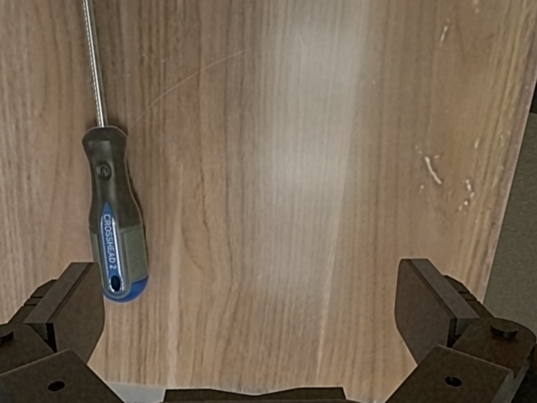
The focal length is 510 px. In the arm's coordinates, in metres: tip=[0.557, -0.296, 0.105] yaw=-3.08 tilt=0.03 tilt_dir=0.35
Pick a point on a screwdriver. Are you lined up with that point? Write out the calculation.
Screwdriver: at (107, 216)
Spot straight below the gripper: (252, 155)
Gap right in the picture ~ -0.088 m
Gap up in the picture ~ -0.030 m
Picture right, in the arm's axes = (cos(yaw), sin(yaw)) = (cos(-3.08), sin(-3.08)) = (-0.998, -0.062)
Picture up, in the arm's axes = (-sin(yaw), cos(yaw)) = (0.062, -0.998)
Move = gap right * picture right + gap up * picture up = -0.088 * (-0.998, -0.062) + (-0.030) * (0.062, -0.998) = (0.086, 0.035) m
New position = tip + move = (0.557, -0.296) + (0.086, 0.035) = (0.643, -0.261) m
Distance to move = sqrt(0.086**2 + 0.035**2) = 0.093 m
Lined up (within 0.02 m)? 0.093 >= 0.02, so no
